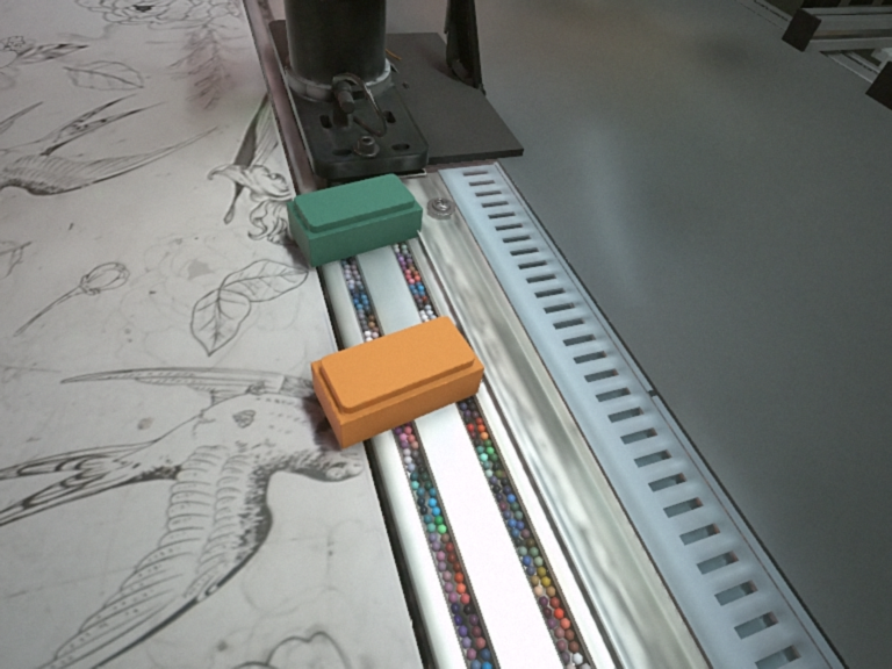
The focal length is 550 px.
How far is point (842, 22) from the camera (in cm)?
53.3
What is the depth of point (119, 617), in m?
0.174
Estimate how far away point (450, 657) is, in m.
0.176
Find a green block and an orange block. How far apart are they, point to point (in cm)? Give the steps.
Green block: at (326, 211), depth ≈ 27.5 cm
Orange block: at (416, 368), depth ≈ 21.8 cm
Gap in the image plane ≈ 8.9 cm
Depth gap = 27.5 − 21.8 = 5.7 cm
Straight-line distance = √(gap in the image plane² + depth gap²) = √(8.9² + 5.7²) = 10.6 cm
